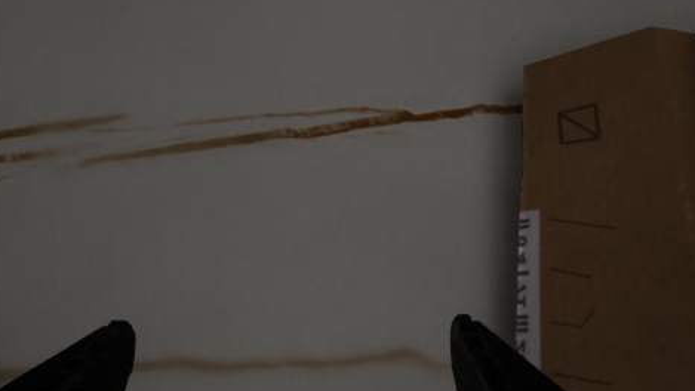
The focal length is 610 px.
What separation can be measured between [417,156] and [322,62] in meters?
0.06

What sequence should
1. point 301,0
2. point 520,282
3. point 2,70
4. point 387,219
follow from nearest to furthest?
point 520,282, point 387,219, point 2,70, point 301,0

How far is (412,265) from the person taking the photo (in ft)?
0.68

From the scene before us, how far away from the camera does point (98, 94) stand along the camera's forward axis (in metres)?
0.23

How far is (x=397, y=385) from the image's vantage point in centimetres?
18.7

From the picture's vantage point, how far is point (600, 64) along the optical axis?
21.4cm

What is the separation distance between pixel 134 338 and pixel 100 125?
0.16 meters

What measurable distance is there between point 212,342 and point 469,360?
0.425 feet

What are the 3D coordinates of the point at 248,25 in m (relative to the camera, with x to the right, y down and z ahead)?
(-0.041, -0.071, 0.255)

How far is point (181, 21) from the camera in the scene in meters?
0.25

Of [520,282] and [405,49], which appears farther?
[405,49]

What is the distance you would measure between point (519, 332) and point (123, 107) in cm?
16.3

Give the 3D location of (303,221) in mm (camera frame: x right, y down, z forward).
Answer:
(-15, 9, 212)

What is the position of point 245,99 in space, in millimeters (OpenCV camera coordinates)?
(-40, -37, 236)

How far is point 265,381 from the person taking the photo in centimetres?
18.6

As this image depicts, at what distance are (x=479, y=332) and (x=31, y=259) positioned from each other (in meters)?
0.17

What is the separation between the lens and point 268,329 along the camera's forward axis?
193mm

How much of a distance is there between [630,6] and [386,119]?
0.13 metres

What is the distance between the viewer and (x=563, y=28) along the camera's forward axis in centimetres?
26.4

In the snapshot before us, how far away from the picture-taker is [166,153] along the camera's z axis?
223 millimetres

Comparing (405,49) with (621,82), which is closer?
(621,82)

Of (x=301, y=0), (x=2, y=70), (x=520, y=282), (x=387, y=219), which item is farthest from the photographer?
(x=301, y=0)
